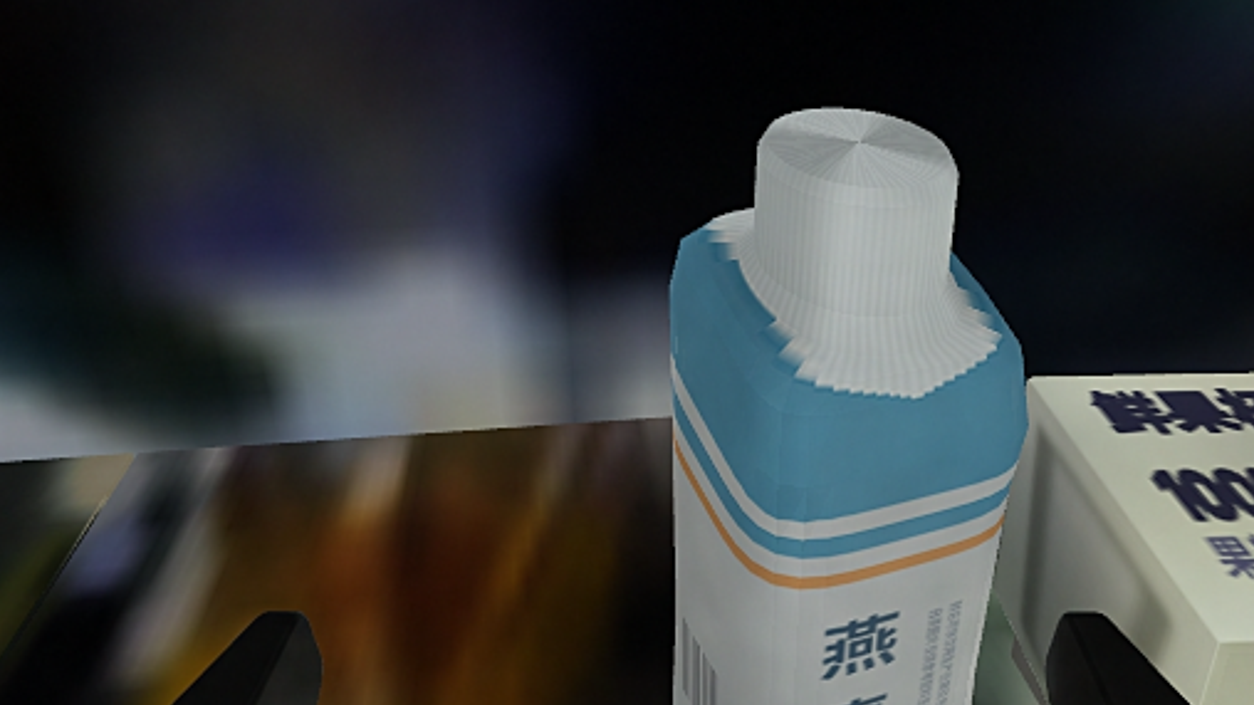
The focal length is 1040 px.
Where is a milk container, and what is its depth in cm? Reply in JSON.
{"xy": [817, 379], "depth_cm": 15.2}
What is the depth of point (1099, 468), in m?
0.169
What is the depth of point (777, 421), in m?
0.151
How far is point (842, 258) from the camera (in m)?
0.152
